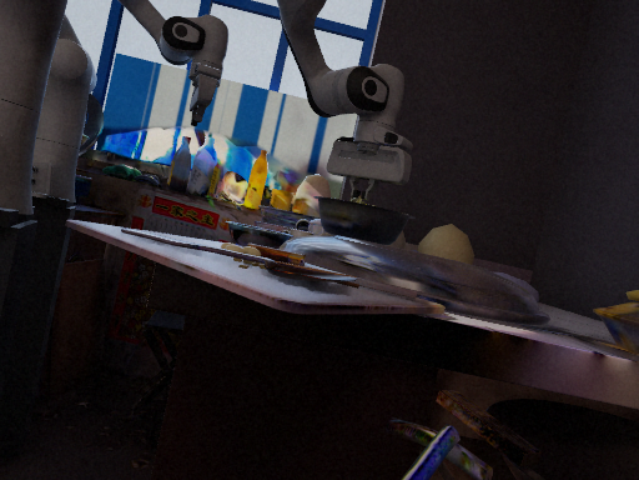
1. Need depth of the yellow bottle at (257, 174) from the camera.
5.9 ft
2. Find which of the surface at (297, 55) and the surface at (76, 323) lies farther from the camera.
The surface at (76, 323)
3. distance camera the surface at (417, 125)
6.1 ft
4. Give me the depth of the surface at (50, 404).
4.6 ft
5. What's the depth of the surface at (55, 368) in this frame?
4.7 ft
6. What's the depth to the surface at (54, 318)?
4.6 ft
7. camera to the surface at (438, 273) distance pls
2.5 ft
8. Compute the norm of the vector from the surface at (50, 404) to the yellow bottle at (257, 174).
3.4 ft
